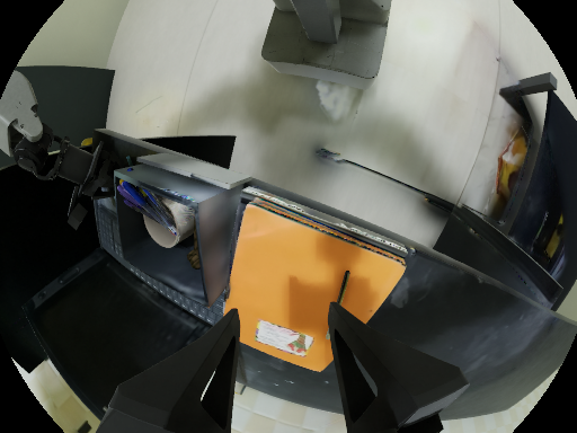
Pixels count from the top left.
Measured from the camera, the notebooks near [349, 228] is 23.1 centimetres away.
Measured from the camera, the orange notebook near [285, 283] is 25.9 centimetres away.
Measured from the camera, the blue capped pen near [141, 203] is 25.9 centimetres away.
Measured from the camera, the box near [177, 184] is 22.9 centimetres away.
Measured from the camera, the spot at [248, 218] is 24.1 centimetres away.
